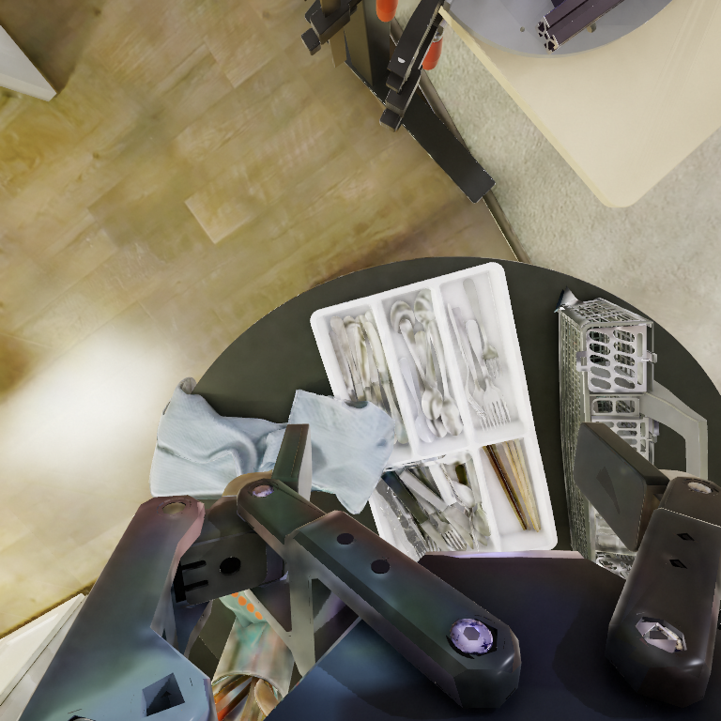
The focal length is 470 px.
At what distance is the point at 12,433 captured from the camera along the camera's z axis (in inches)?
66.55

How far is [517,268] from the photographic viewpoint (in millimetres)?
716

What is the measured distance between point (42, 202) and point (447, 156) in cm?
121.9

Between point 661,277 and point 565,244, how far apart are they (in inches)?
12.02

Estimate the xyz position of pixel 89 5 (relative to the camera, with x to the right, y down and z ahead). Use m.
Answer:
(-0.731, -0.959, 1.279)

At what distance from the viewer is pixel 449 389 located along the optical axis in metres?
0.776

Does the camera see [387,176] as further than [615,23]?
Yes

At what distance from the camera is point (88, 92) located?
134.4cm

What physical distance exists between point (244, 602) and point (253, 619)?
0.039 metres

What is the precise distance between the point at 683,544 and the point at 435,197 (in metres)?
1.401

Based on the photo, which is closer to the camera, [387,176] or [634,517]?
[634,517]

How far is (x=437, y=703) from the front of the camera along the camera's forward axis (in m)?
0.062

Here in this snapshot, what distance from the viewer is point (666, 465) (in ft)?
2.625

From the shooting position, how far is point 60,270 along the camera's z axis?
4.934 ft

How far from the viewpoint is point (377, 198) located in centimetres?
138.8

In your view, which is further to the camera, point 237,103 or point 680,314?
point 680,314

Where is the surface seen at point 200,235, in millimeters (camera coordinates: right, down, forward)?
(-489, -383, 1447)

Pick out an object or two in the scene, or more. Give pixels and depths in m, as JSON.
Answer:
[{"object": "spoon", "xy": [456, 423], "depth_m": 0.783}, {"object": "white cutlery tray", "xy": [450, 291], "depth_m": 0.729}]
